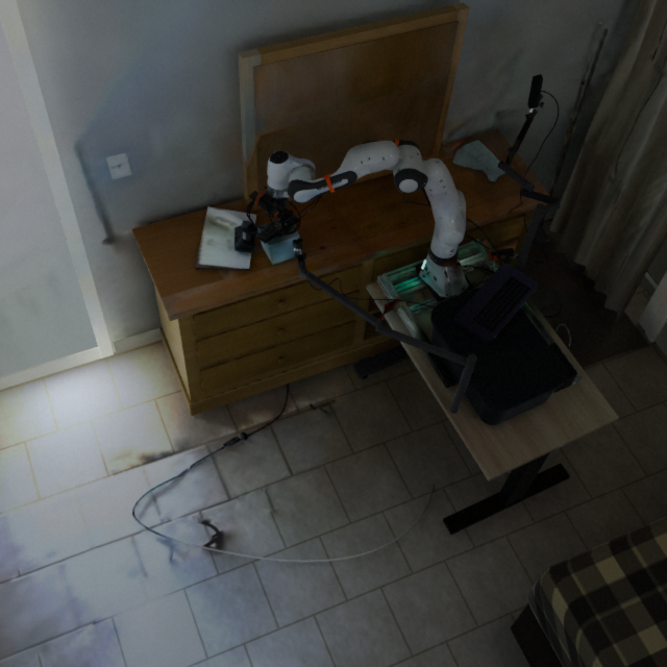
The distance from the black container at (520, 349) to the chest drawer at (211, 375) is 139 centimeters.
The chest drawer at (211, 375) has a depth from the camera of 393 centimeters.
Along the camera's viewing axis, the black container at (520, 349) is 337 centimeters out.
The towel at (486, 157) lies at roughly 403 centimeters from the camera.
The camera is separated from the spot at (257, 285) by 355 centimeters.
Of the spot at (537, 608) and the spot at (233, 359), the more remote from the camera is the spot at (233, 359).
From the camera's viewpoint, the closer of the spot at (281, 53) and the spot at (643, 44) is the spot at (281, 53).
